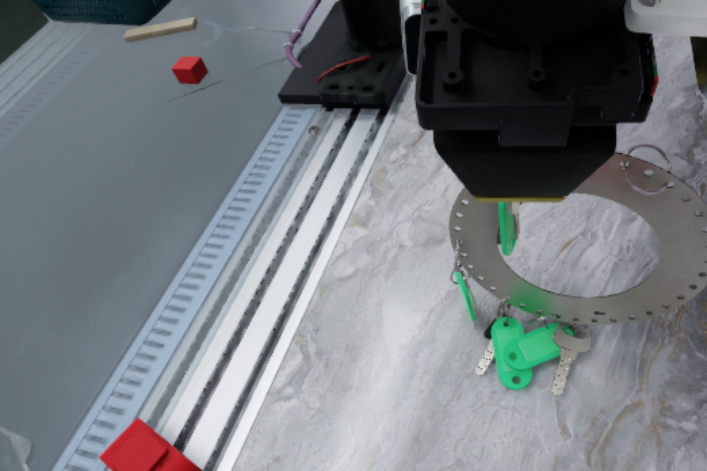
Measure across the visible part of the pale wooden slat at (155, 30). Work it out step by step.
Physical size ≈ 9.9 cm
Edges: (123, 37), (197, 22)
Apparent size = sqrt((197 - 123)^2 + (37 - 22)^2) = 76 px
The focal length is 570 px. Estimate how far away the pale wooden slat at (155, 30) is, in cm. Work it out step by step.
Distance from the camera = focal length * physical size / apparent size = 570 * 9.9 / 76 = 74.2 cm
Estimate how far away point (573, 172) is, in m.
0.200
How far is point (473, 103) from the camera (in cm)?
15.0
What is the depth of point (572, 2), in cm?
14.6
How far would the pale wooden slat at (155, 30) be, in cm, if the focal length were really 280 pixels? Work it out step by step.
Distance from the camera = focal length * physical size / apparent size = 280 * 9.9 / 76 = 36.5 cm
